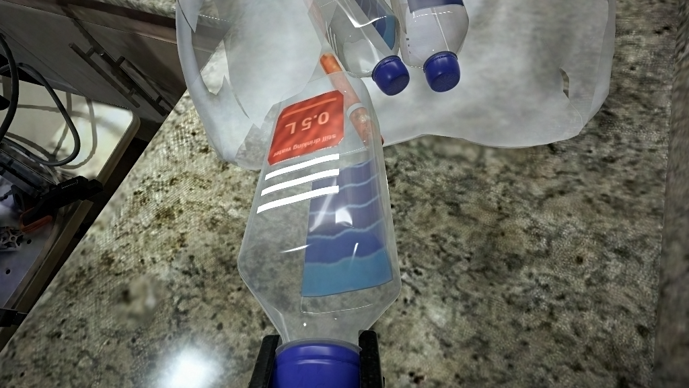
the bottle at (305, 192) distance from lens: 13.1 cm.
nearer of the surface at (538, 375) and the surface at (467, 207): The surface at (538, 375).
Euclidean the bottle at (305, 192)–the surface at (467, 207): 19.5 cm.
depth at the surface at (652, 217): 26.1 cm.
range the surface at (652, 217) to the surface at (116, 347): 45.1 cm.
camera range to the surface at (200, 280): 28.2 cm.
the surface at (407, 276) depth value: 26.4 cm.
